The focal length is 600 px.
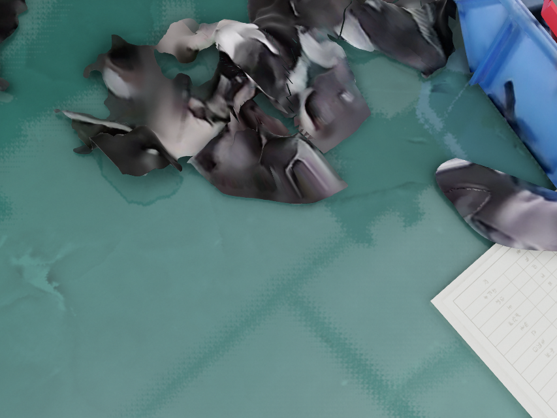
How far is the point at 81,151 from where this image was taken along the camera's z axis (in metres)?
0.371

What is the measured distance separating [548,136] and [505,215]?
2.55 inches

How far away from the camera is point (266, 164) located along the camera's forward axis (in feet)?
1.182

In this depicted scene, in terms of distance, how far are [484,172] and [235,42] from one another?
0.182 meters

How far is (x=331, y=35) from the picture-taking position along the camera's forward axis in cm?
42.6

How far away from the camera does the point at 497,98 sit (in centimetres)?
41.8

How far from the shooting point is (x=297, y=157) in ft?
1.175

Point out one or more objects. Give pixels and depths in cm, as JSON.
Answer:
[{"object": "black offcut", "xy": [122, 143], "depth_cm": 35.3}, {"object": "grey offcut", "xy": [320, 114], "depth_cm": 39.1}, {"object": "dark strip", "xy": [497, 215], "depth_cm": 36.9}, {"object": "curled offcut", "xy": [248, 60], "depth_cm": 38.3}, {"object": "dark scraps", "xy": [238, 169], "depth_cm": 36.7}]

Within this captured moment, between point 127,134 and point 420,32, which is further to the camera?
point 420,32

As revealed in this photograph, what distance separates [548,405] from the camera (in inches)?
12.83

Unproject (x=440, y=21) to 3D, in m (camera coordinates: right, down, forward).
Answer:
(0.115, -0.133, 0.423)

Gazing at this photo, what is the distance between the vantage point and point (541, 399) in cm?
32.7

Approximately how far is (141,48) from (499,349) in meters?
0.289

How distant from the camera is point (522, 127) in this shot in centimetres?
40.6

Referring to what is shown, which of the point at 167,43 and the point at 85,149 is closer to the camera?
the point at 85,149

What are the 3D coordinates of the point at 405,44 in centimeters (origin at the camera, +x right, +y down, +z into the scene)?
(9.2, -11.9, 43.2)

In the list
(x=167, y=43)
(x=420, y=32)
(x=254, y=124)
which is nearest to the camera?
(x=254, y=124)

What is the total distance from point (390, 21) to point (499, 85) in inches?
3.46
